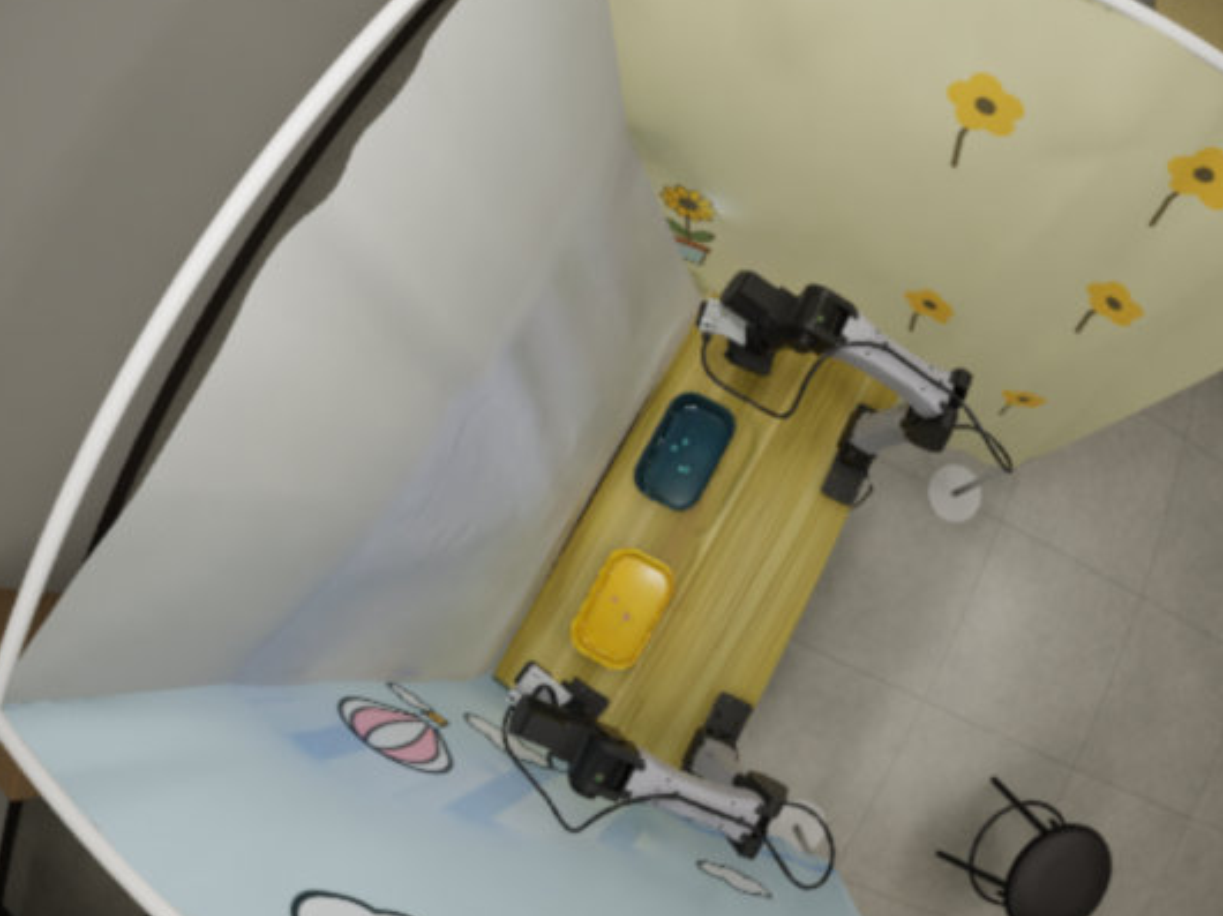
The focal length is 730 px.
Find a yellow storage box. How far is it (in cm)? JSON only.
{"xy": [644, 591], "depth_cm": 136.5}
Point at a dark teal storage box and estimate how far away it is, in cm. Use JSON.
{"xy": [674, 490], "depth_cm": 139.9}
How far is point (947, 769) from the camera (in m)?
1.915
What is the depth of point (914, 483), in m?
2.095
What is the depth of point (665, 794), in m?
0.808
